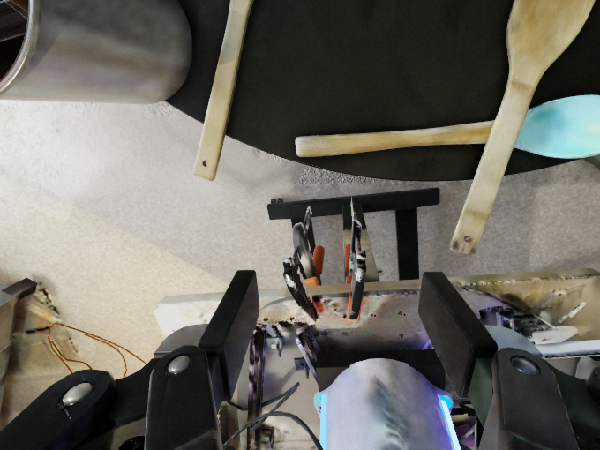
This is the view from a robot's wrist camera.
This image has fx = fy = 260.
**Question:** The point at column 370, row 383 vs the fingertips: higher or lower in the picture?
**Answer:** lower

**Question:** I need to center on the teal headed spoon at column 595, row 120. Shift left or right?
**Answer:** right

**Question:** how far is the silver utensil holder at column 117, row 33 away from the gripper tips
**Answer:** ~22.3 cm

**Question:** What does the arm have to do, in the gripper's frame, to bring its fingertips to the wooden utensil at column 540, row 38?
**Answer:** right: 19.3 cm, up: 13.5 cm, forward: 17.5 cm

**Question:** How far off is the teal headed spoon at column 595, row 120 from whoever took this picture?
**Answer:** ~24.5 cm

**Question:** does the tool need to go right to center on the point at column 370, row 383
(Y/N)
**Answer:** Y

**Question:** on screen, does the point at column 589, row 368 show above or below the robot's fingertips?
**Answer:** below

